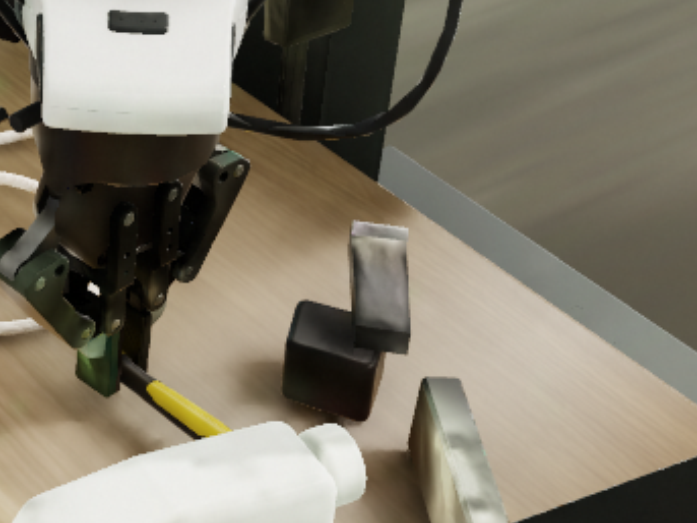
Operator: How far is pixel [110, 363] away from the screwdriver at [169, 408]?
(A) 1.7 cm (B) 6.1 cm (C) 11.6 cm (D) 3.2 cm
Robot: D
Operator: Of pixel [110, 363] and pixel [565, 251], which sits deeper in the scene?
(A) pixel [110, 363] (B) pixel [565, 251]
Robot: B
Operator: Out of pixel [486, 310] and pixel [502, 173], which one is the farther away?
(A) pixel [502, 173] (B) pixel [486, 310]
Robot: A
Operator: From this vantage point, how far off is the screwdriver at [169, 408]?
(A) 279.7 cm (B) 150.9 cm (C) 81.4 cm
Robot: C
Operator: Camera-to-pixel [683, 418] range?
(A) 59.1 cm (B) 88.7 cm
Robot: B
